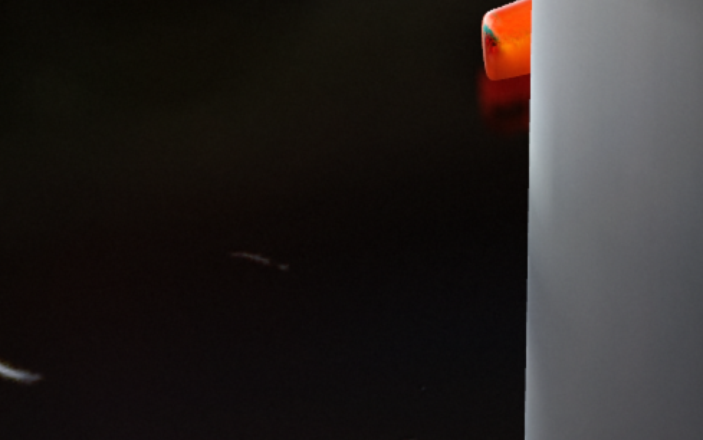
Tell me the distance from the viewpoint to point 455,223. Around 0.68 meters
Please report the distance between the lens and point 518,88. Around 0.71 meters
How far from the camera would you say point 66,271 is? Around 0.67 meters
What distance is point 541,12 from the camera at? Around 0.48 meters
